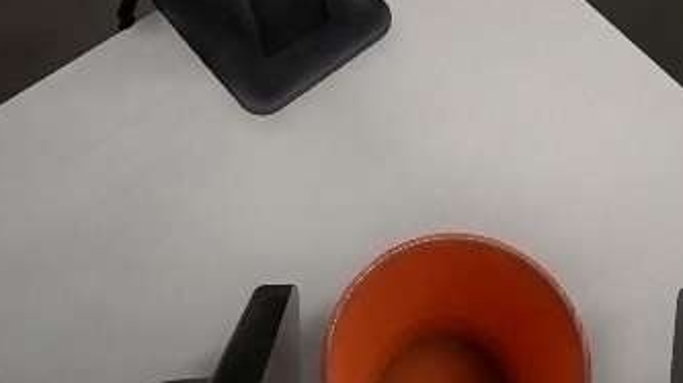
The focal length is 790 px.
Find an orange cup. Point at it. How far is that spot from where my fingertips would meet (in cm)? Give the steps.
Where the fingertips would meet: pixel (482, 317), depth ≈ 14.4 cm
Orange cup: pixel (505, 375), depth ≈ 16.7 cm
Ahead = object depth − fingertip depth = 16.7 − 14.4 = 2.3 cm
Right of the fingertips ≈ 0.7 cm
Down from the fingertips ≈ 1.9 cm
Straight-line distance = √(ahead² + right² + down²) = √(2.3² + 0.7² + 1.9²) = 3.1 cm
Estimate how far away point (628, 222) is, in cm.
18.7
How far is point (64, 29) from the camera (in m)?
0.983
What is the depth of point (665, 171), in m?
0.193
